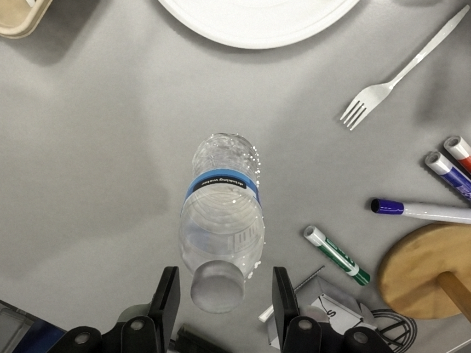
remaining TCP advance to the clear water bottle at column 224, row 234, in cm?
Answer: 2.1 centimetres along the approach axis.
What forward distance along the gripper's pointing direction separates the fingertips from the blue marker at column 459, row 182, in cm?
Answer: 18.1 centimetres.
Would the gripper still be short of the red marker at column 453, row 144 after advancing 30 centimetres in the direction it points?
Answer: no
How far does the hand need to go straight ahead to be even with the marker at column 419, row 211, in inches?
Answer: About 7.3 inches along the axis.
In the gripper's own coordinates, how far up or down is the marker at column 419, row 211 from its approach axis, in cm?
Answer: Go 4.1 centimetres down.
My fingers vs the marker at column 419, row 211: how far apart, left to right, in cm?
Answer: Should be 22.0 centimetres right.
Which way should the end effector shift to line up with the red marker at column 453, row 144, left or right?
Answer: Hmm, right.
